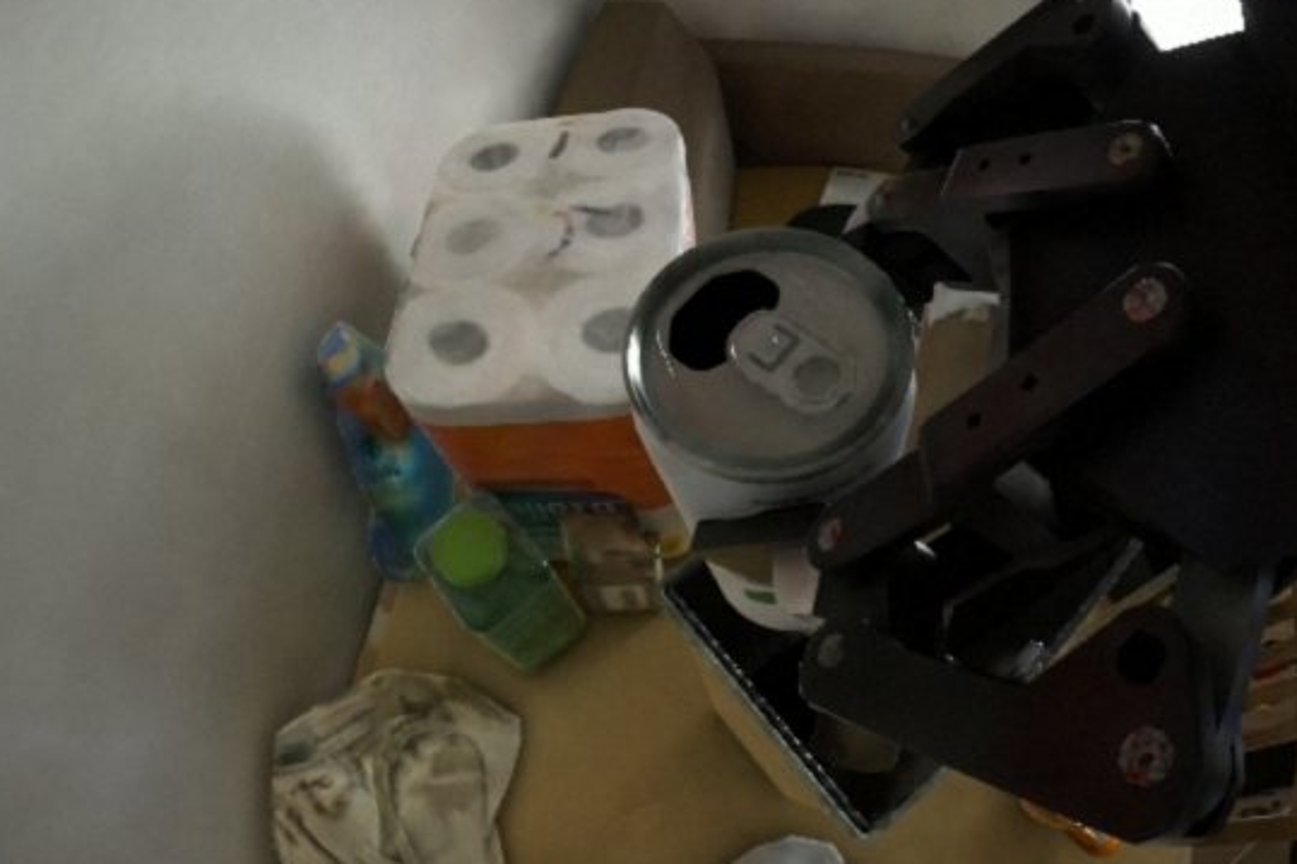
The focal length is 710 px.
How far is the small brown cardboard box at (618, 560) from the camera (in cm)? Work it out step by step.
True span ≈ 7.9 cm
Endpoints: (567, 563), (661, 558)
Span in the image = √((661 − 567)² + (563 − 558)²) = 94 px
Depth = focal length × true span / span in the image = 710 × 7.9 / 94 = 59.7 cm
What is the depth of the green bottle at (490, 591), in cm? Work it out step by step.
True span ≈ 8.2 cm
Endpoints: (457, 618), (541, 551)
Span in the image = √((541 − 457)² + (618 − 551)²) = 107 px
Depth = focal length × true span / span in the image = 710 × 8.2 / 107 = 54.4 cm
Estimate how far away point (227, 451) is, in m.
0.50
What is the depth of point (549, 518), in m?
0.61
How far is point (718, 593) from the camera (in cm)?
36.1
